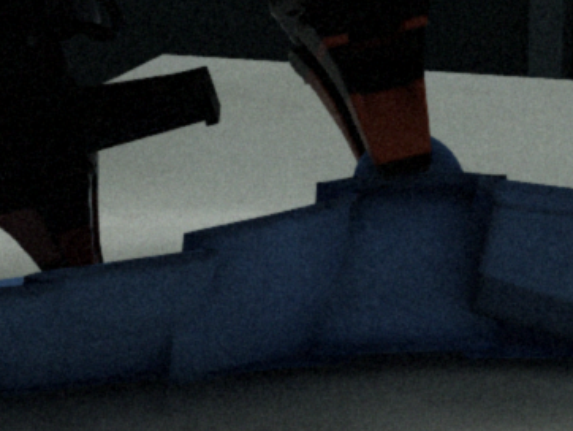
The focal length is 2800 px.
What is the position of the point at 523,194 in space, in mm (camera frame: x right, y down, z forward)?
(97, -9, 1142)

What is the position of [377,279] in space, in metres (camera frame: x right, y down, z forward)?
(0.038, 0.027, 1.160)

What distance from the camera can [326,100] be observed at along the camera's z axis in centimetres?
118.0

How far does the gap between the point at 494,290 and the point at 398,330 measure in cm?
4.5

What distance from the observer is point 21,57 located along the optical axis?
44.92 inches

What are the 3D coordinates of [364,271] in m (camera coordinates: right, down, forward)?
(0.032, 0.023, 1.159)

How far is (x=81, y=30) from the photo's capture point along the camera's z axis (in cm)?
114.6

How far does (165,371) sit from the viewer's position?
1.141 metres

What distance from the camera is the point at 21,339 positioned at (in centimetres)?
109.4

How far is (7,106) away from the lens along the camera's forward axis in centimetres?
114.5

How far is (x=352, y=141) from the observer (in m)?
1.169

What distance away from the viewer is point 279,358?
1158mm

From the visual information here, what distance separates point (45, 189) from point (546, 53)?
171.3cm

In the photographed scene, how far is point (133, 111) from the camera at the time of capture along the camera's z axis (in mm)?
1157

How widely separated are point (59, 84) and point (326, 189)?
0.390ft

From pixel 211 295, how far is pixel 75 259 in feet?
0.291

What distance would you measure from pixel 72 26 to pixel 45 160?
2.22 inches

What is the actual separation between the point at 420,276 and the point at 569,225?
0.067 metres
